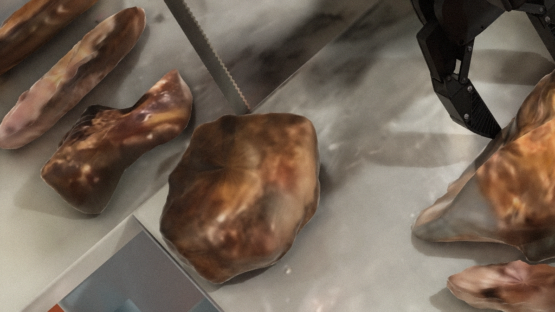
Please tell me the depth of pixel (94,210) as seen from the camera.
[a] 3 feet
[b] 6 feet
[b] 6 feet

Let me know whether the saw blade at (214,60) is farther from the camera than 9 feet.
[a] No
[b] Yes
[a] No

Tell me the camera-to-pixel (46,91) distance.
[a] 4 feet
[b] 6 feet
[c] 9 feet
[b] 6 feet

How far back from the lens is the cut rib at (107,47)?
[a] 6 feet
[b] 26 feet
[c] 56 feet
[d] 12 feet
[a] 6 feet

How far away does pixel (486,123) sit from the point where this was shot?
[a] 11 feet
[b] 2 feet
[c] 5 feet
[c] 5 feet

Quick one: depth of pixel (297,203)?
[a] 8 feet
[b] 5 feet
[b] 5 feet

